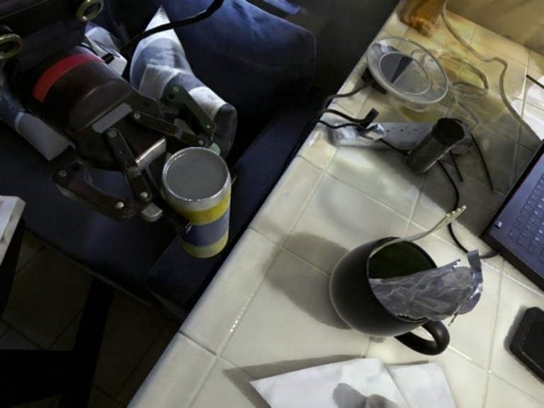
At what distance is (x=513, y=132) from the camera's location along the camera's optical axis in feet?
1.981

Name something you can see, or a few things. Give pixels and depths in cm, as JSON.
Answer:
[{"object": "small jar", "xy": [423, 156], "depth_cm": 47.3}, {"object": "clear round dish", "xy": [385, 61], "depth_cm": 58.7}, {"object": "yellow blue cylinder", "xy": [200, 179], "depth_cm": 23.7}, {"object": "crumpled plastic wrapper", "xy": [415, 295], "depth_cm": 26.4}]

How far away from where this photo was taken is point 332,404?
0.311 m

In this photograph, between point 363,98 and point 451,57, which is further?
point 451,57

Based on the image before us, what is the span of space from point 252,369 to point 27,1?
1.205ft

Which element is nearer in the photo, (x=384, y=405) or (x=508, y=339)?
(x=384, y=405)

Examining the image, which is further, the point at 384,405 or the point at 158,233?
the point at 158,233

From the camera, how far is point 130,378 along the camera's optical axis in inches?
42.00

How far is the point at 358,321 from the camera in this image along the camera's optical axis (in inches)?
12.27

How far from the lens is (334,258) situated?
40.9 centimetres

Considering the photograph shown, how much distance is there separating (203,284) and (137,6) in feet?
2.809

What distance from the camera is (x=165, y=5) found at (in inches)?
33.71

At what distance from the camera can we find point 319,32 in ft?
3.385

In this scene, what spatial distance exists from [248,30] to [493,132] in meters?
0.677

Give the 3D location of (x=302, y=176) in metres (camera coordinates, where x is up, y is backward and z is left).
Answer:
(0.043, -0.461, -0.049)

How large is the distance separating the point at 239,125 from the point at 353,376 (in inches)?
39.23

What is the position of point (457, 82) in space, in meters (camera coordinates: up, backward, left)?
(0.262, -0.629, -0.400)

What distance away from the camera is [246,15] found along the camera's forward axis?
2.804 ft
